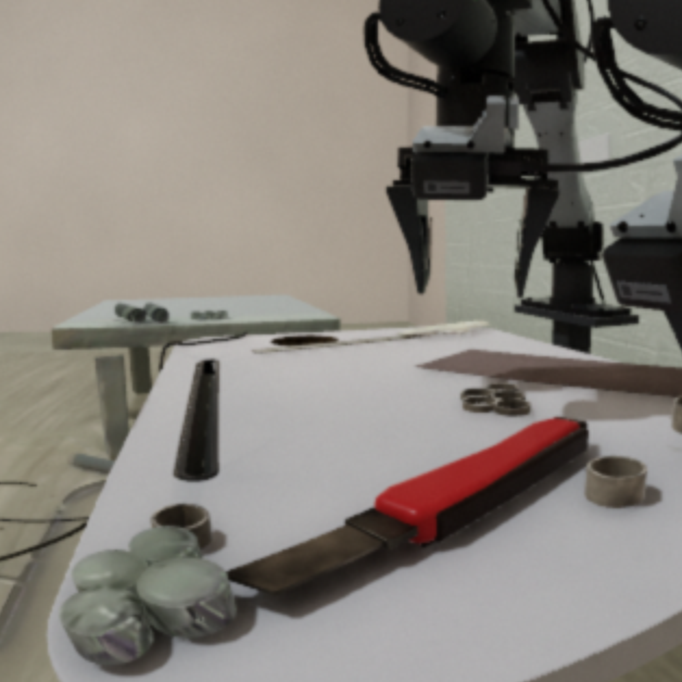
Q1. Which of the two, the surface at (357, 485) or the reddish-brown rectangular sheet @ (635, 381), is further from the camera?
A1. The reddish-brown rectangular sheet @ (635, 381)

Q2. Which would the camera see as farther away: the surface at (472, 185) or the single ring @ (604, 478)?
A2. The surface at (472, 185)

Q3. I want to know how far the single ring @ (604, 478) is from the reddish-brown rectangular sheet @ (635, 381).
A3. Roughly 216 mm

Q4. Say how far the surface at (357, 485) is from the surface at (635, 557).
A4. Roughly 122 mm

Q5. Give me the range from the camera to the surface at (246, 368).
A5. Roughly 491 mm

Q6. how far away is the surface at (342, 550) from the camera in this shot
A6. Roughly 167 mm

